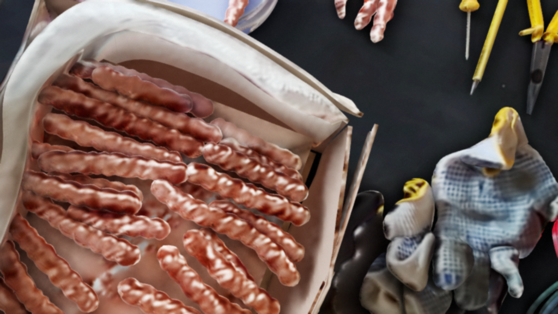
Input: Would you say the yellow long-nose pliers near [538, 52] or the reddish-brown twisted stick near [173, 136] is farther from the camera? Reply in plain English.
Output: Farther: the yellow long-nose pliers
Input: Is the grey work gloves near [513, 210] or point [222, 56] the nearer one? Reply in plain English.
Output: Point [222, 56] is closer.
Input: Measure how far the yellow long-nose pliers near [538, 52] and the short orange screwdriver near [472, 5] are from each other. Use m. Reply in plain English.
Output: Around 0.083 meters.
